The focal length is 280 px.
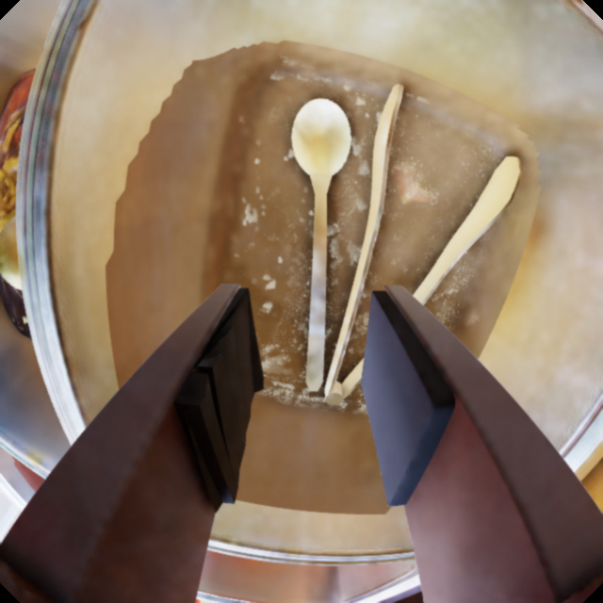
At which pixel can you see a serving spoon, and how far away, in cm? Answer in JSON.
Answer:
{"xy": [313, 139], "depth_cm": 17.4}

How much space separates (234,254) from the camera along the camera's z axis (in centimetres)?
21.0

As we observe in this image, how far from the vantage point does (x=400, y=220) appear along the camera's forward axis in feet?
0.644

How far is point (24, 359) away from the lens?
7.46 inches

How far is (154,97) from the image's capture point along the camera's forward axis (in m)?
0.085

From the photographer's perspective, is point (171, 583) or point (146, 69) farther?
point (146, 69)

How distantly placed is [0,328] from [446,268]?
0.447m

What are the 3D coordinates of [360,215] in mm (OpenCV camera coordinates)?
(43, -62, 196)

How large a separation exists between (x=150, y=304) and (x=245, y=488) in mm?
139

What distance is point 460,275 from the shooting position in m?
0.210

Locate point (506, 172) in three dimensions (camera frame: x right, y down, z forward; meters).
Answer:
(0.149, -0.093, 0.154)

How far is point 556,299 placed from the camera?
0.126 metres

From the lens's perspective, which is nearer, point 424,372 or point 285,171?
point 424,372

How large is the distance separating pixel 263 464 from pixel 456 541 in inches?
7.85

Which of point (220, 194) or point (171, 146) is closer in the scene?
point (171, 146)

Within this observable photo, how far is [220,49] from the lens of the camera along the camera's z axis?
0.105 metres

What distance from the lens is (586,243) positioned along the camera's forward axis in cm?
10.4

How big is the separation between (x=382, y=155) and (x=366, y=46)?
0.231 ft
